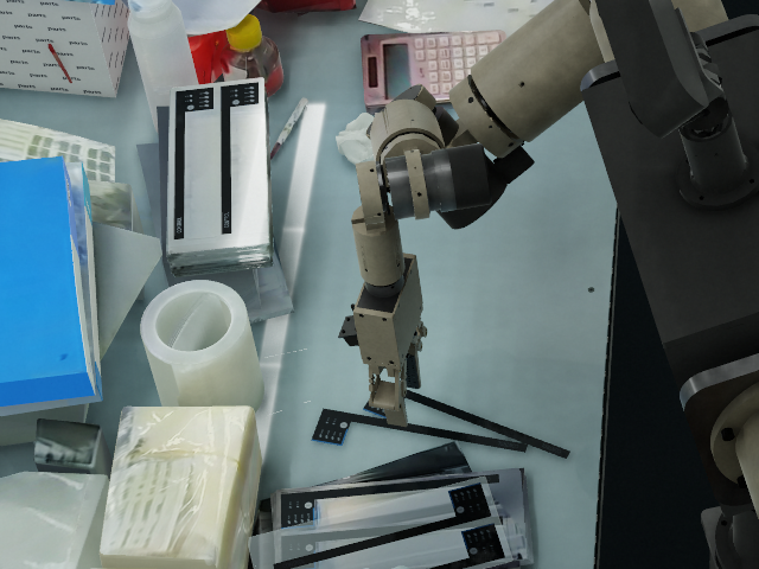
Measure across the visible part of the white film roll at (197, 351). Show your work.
Physical size ≈ 11.0 cm
Edge pixels: (149, 363), (253, 339)
Size in pixels = √((253 - 149)² + (363 - 339)²) = 107 px
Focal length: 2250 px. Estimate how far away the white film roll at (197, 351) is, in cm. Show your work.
Depth = focal length × physical size / size in pixels = 2250 × 11.0 / 107 = 231.3 cm
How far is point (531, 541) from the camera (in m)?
2.228
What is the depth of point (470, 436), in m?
2.320
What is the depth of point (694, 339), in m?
1.736
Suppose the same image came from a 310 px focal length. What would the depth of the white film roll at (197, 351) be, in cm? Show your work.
Depth = focal length × physical size / size in pixels = 310 × 11.0 / 107 = 31.9 cm
